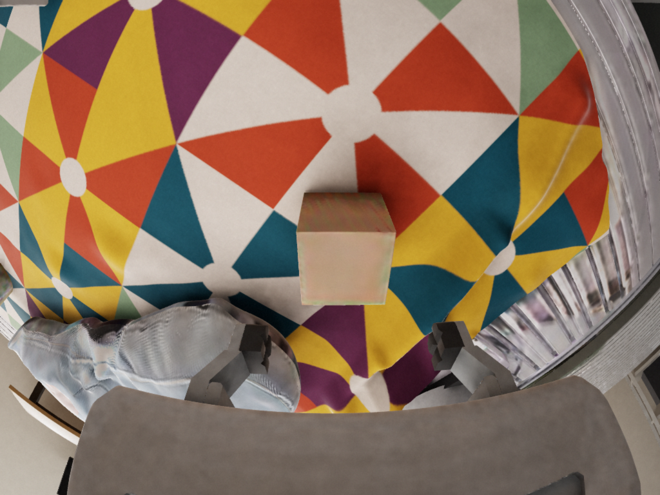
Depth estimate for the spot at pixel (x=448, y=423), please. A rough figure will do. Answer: ~0.07 meters
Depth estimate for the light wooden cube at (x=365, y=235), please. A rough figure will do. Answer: ~0.17 meters
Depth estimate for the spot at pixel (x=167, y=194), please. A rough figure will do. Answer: ~0.22 meters
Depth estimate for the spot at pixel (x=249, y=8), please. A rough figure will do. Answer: ~0.14 meters
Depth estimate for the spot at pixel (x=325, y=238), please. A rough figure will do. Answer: ~0.17 meters
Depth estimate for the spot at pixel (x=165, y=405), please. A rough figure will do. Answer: ~0.08 meters
